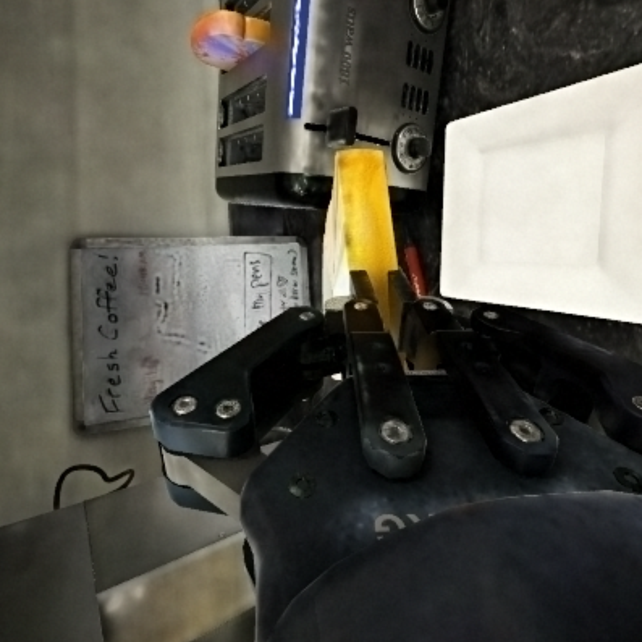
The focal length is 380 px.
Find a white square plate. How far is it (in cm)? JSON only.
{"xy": [523, 173], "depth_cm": 34.3}
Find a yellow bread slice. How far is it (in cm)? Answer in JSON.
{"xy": [358, 214], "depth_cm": 16.7}
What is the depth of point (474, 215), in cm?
38.2
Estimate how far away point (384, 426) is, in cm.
7.3
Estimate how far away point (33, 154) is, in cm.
54.2
